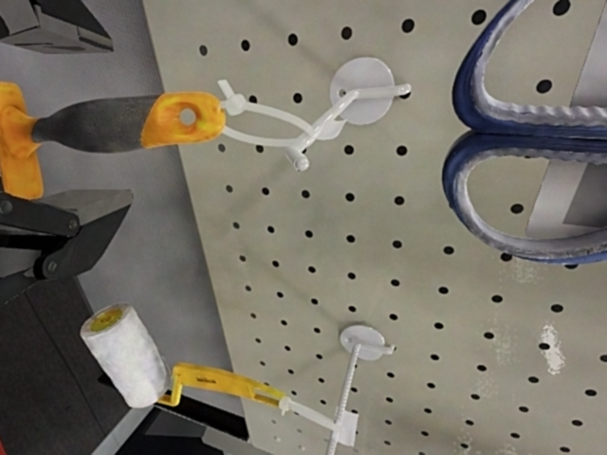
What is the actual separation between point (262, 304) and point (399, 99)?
0.187 meters

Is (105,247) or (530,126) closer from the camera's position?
(530,126)

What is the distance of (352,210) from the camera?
212 millimetres

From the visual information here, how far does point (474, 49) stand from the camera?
82 mm

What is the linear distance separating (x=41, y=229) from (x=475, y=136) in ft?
0.405

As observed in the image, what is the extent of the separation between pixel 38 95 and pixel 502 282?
0.423 m

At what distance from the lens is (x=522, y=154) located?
0.089 metres

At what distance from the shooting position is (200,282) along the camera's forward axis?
0.363 meters

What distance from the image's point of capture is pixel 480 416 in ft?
0.818

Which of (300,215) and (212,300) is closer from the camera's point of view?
(300,215)

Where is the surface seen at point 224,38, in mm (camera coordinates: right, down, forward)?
(-45, -107, 193)

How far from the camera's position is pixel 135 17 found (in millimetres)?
251

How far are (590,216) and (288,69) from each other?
0.494ft

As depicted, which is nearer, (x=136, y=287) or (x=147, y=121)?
(x=147, y=121)

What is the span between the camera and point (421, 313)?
227mm

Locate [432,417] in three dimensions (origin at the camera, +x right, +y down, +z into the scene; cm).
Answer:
(9.9, 14.8, 26.8)

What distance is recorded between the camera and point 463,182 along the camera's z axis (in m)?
0.100

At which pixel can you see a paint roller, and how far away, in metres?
[125, 333], 0.240 metres
